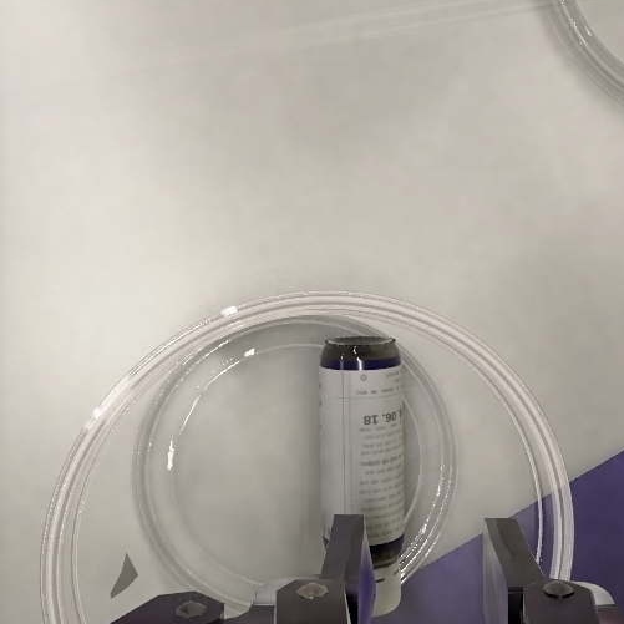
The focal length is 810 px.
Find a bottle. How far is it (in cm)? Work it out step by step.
Location: (348, 369)
Endpoints: (320, 453), (403, 452)
Size in pixels = √((403 − 320)² + (453 − 452)²) = 83 px
Physical size ≈ 2.4 cm
Distance from the camera = focal length × physical size / size in pixels = 810 × 2.4 / 83 = 23.4 cm
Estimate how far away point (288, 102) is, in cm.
24.4
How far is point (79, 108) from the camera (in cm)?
23.2
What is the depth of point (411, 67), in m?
0.252
